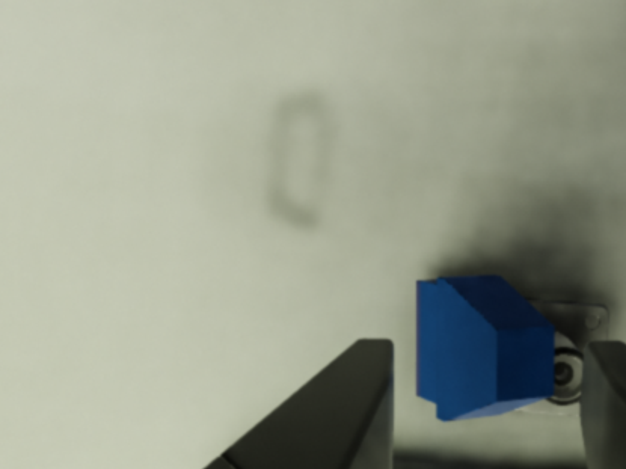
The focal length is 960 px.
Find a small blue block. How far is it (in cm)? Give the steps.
Location: (468, 349)
Edges: (485, 274), (485, 416)
Size in the image = 416 − 274 = 142 px
Real size ≈ 2.0 cm
Depth = focal length × real size / size in the image = 960 × 2.0 / 142 = 13.5 cm
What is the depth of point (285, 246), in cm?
15.3
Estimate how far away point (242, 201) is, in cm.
15.3
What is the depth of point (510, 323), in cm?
12.9
